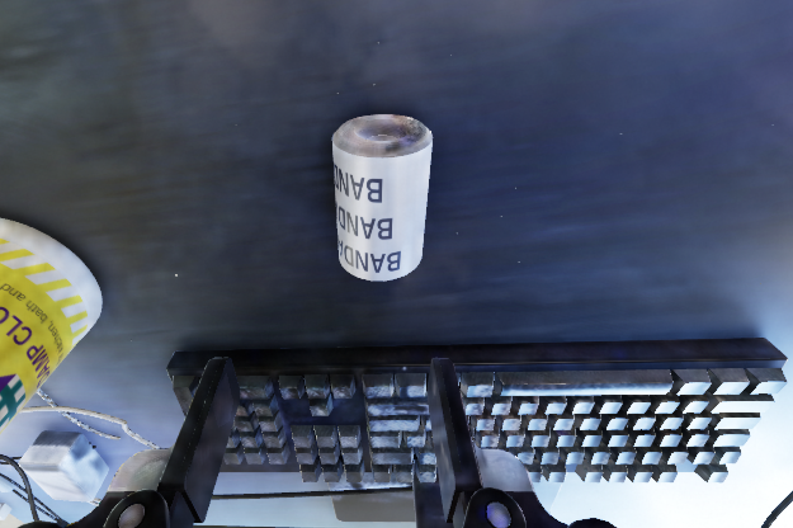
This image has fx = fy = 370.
- the bandage roll L/R of the jaws: right
- the white power adapter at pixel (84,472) relative to gripper: left 10.3 inches / down 11.4 inches / forward 3.9 inches
- the spot at pixel (605,142) above/below tool axis (wrist cam): up 1.6 inches
- sideways offset of the spot at pixel (282,111) from fingertips: left 1.2 inches
